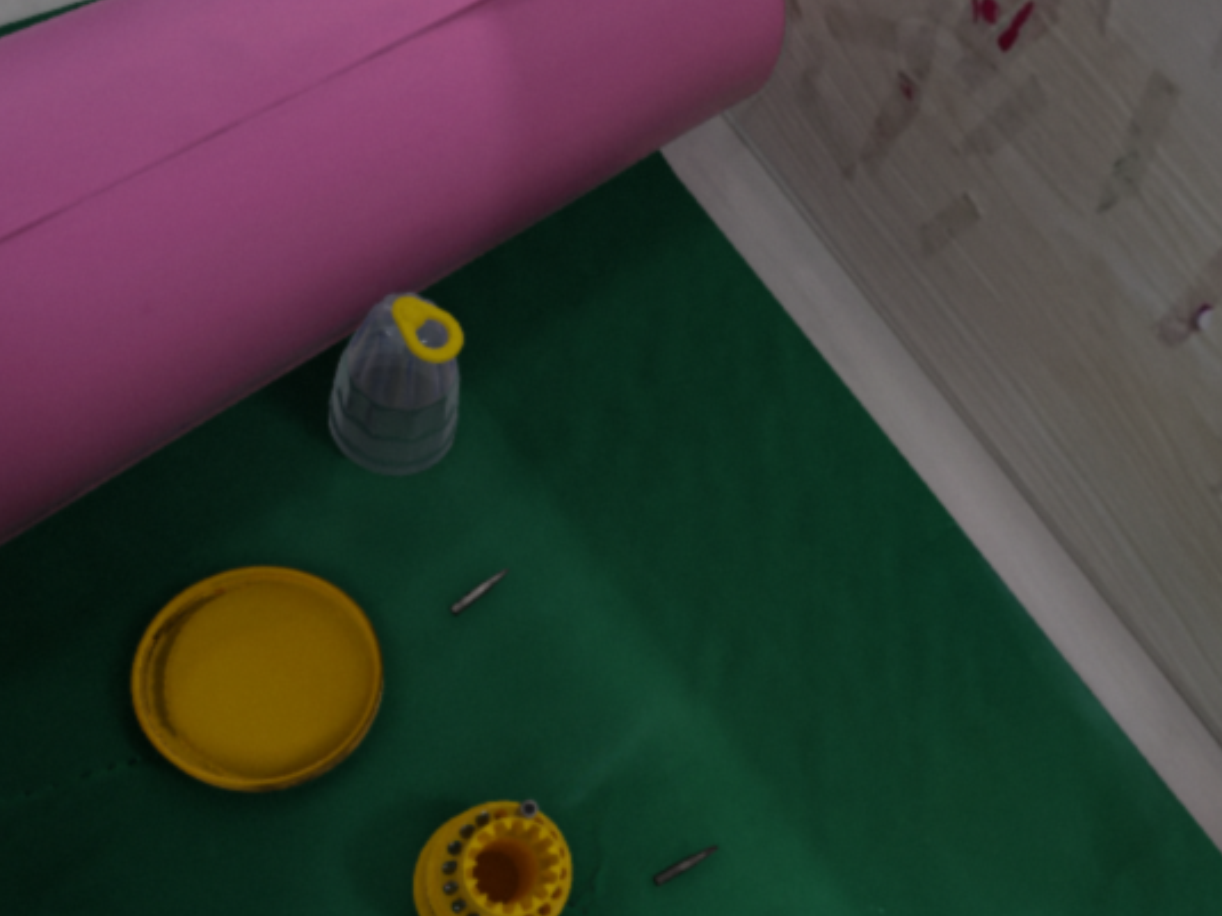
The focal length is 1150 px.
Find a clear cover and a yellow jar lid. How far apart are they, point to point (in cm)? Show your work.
Clear cover: at (412, 410), depth ≈ 41.6 cm
Yellow jar lid: at (222, 688), depth ≈ 40.6 cm
Offset across the image ≈ 11.8 cm
Depth offset = 41.6 - 40.6 = 1.0 cm
Straight-line distance = √(offset across the image² + depth offset²) = √(11.8² + 1.0²) = 11.8 cm
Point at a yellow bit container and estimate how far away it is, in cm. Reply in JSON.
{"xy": [528, 876], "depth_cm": 40.0}
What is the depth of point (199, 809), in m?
0.39
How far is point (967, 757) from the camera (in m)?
0.51
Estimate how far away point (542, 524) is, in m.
0.47
